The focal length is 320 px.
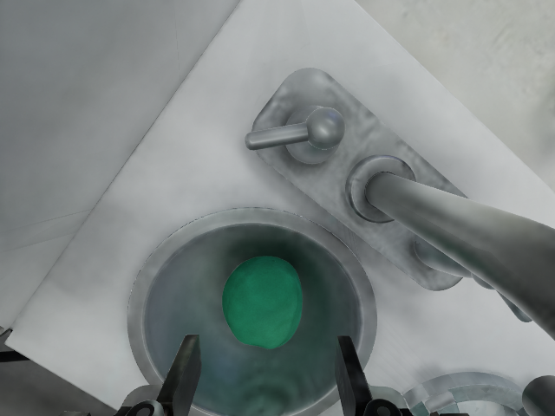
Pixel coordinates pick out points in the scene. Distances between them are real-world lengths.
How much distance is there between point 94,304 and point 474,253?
217mm

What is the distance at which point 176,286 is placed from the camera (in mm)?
240

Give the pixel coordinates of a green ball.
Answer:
(270, 319)

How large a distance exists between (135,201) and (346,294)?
0.156m

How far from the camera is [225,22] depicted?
17.5cm

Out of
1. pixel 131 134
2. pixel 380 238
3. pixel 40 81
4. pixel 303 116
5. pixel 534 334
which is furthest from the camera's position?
pixel 534 334

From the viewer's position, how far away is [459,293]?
214mm

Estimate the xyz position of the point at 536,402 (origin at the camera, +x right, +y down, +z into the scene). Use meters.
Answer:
(0.096, 0.072, 0.118)

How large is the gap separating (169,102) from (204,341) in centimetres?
18.6

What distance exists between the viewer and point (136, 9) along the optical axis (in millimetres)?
100

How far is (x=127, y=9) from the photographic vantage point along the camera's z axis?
0.096 m

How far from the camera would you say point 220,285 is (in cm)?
27.1

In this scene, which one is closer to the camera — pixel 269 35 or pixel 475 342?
pixel 269 35

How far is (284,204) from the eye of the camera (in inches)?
7.76

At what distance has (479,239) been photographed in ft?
0.267

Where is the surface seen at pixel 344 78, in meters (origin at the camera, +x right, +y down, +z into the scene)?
(0.039, -0.074, 0.182)

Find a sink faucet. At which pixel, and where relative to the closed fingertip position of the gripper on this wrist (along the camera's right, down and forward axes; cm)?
[435, 216], offset (5.5, -6.4, -5.2)

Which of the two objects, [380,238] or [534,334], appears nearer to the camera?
[380,238]

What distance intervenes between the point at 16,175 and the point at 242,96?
115 mm

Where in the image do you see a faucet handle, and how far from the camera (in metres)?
[312,129], 0.124 metres
